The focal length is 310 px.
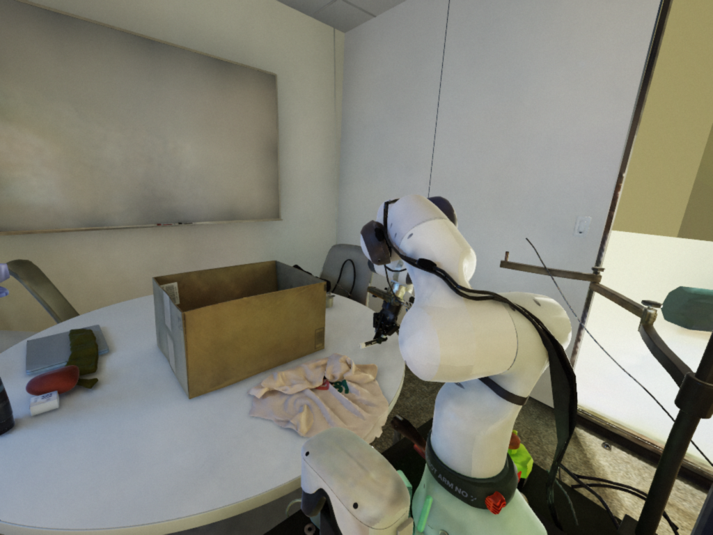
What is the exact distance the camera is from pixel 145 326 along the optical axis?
4.138 feet

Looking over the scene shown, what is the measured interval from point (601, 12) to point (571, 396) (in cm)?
210.4

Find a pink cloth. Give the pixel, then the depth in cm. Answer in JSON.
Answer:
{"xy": [361, 398], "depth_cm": 88.6}

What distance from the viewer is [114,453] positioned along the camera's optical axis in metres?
0.68

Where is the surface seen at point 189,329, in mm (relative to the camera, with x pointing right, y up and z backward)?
(-436, -161, -817)

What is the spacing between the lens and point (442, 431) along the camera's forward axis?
1.481 feet

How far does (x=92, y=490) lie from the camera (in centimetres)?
60.0

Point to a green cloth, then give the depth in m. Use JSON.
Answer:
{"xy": [86, 353], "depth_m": 1.001}

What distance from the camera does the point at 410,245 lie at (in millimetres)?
518

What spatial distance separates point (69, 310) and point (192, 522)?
1568 mm

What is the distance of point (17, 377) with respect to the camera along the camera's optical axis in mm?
911

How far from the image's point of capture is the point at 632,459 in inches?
64.56

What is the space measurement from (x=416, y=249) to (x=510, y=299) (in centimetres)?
15.7

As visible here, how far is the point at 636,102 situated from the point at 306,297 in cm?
184.7

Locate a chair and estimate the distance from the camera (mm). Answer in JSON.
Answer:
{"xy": [37, 288], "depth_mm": 1427}

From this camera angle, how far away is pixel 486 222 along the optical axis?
2.18 metres

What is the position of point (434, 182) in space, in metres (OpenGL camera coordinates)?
(0.613, 0.673, -2.463)

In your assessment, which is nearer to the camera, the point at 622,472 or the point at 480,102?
the point at 622,472

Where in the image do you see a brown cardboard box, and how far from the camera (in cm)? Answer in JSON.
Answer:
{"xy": [215, 340], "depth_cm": 87.2}

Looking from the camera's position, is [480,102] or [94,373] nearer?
[94,373]

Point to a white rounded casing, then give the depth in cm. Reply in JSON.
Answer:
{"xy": [331, 471], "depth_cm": 39.6}

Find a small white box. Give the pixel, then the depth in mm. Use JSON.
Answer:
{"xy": [35, 407], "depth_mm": 774}

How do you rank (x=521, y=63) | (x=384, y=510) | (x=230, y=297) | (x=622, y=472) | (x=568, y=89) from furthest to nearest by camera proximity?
(x=521, y=63) → (x=568, y=89) → (x=622, y=472) → (x=230, y=297) → (x=384, y=510)
